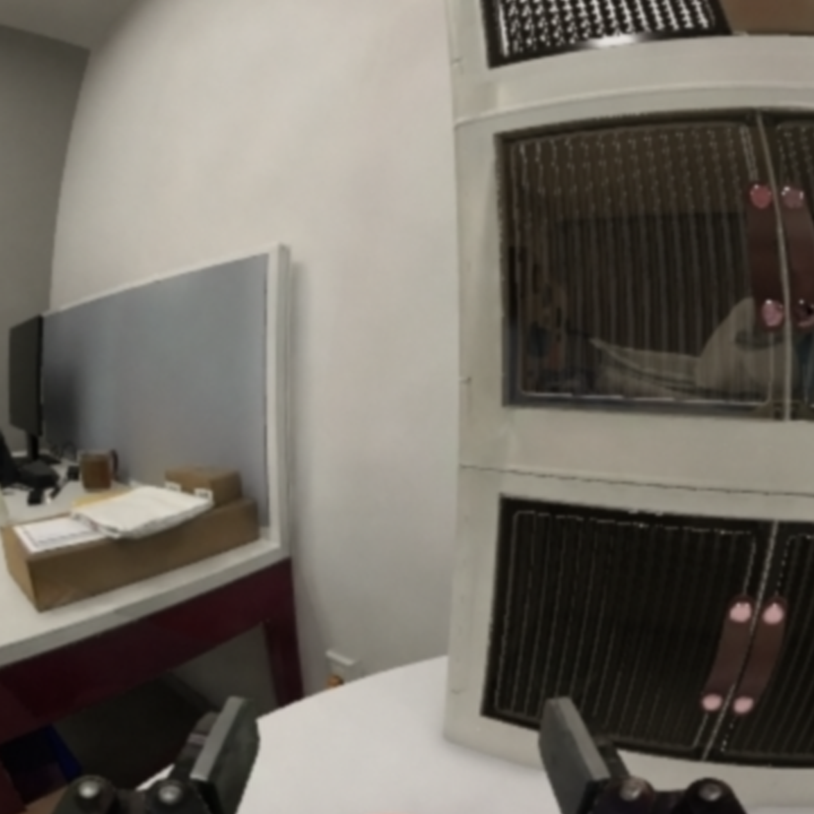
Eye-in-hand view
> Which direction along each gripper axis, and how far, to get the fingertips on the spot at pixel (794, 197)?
right: 24.6 centimetres, up: 21.3 centimetres, forward: 8.5 centimetres
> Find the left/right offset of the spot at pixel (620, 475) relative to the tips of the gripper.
right: 14.8 centimetres
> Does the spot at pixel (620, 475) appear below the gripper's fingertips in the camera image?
no
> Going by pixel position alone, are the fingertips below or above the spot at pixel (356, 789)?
above
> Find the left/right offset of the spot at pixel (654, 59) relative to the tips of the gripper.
right: 18.3 centimetres
